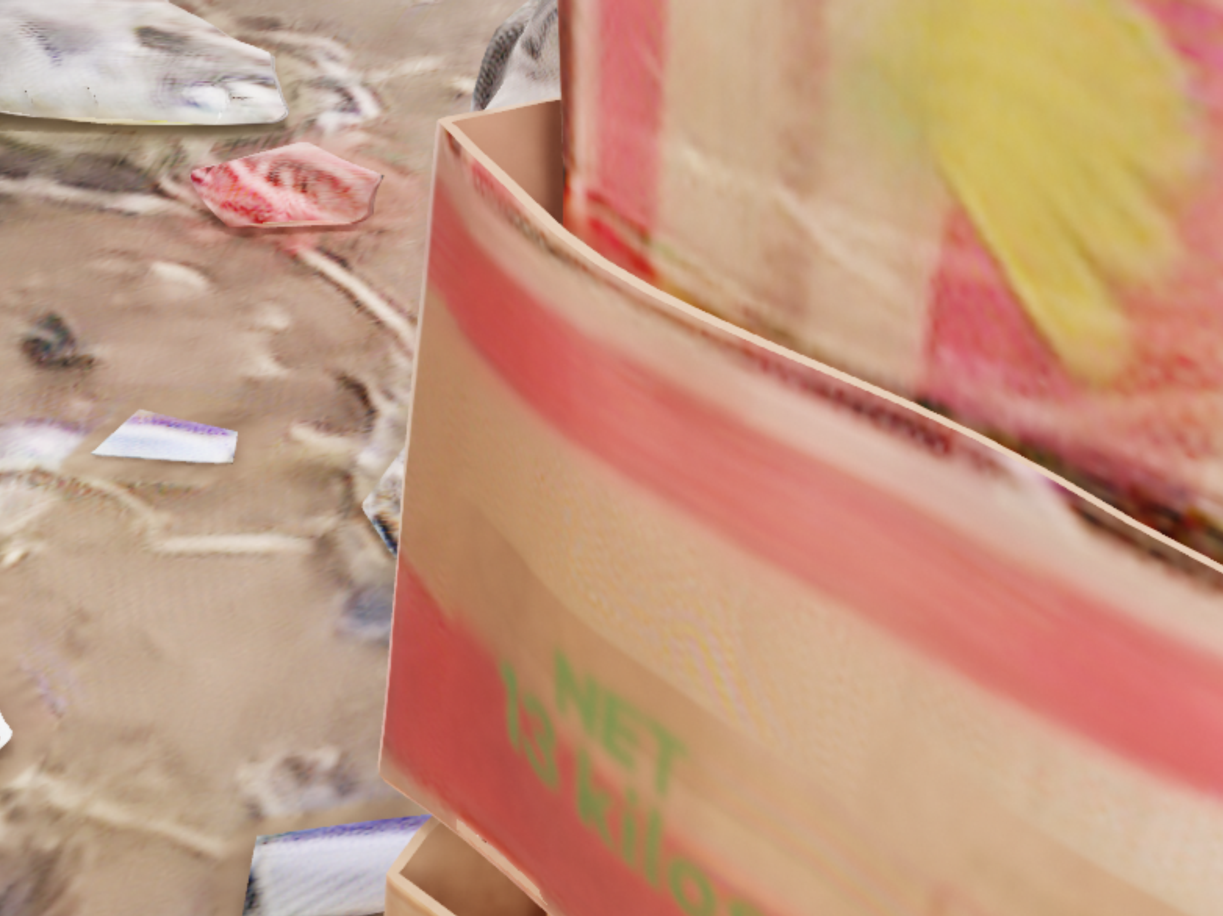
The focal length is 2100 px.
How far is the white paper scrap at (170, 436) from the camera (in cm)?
156.2
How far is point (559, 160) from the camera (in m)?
0.71
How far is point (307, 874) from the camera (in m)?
1.17
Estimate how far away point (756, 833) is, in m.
0.61
